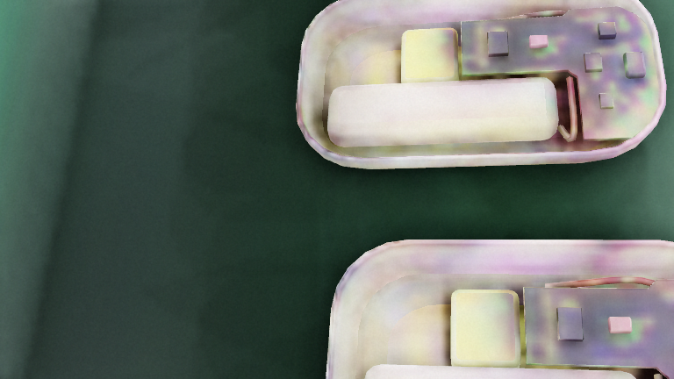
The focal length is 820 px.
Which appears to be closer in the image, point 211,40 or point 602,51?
point 602,51

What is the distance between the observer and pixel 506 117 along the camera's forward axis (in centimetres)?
19.3

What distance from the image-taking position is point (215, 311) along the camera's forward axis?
193 millimetres

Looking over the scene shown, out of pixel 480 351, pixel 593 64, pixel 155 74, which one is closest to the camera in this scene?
pixel 480 351

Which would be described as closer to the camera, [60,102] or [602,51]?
[602,51]

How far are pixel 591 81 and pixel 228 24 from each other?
0.102 meters

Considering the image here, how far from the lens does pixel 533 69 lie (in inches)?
7.78

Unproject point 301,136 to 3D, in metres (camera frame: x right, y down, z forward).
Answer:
(-0.009, -0.014, 0.213)

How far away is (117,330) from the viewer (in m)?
0.195

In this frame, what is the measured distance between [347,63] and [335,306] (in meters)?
0.072

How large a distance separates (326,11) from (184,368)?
0.097 m

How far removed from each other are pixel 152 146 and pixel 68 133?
25 mm

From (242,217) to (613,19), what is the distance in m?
0.104

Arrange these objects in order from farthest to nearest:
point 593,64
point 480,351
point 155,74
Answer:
point 155,74 > point 593,64 > point 480,351

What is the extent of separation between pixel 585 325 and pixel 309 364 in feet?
0.199

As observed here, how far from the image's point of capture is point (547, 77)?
0.207 meters

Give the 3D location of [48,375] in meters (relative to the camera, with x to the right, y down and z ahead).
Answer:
(-0.068, 0.044, 0.192)

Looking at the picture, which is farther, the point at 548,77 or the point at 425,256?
the point at 548,77

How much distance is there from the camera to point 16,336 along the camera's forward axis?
19.8 centimetres

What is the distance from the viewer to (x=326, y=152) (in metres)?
0.194

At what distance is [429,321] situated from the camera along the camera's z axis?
18.2 cm

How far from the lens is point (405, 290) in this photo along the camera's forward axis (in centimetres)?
18.5

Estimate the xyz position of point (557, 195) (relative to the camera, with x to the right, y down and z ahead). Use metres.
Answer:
(0.053, 0.001, 0.195)
